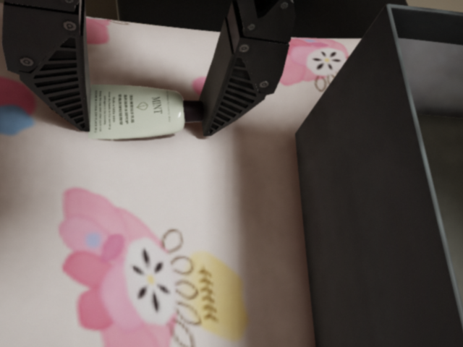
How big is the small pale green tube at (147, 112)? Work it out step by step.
Actual span ≈ 5.0 cm
Edges: (90, 112), (183, 112)
Apparent span = 183 - 90 = 93 px
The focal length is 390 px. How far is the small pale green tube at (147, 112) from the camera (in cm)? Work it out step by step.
Distance = focal length · actual span / apparent span = 390 · 5.0 / 93 = 21.0 cm
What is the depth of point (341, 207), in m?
0.184
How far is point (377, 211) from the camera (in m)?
0.155
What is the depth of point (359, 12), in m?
0.754
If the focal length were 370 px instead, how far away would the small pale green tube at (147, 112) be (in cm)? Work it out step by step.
Distance = focal length · actual span / apparent span = 370 · 5.0 / 93 = 19.9 cm
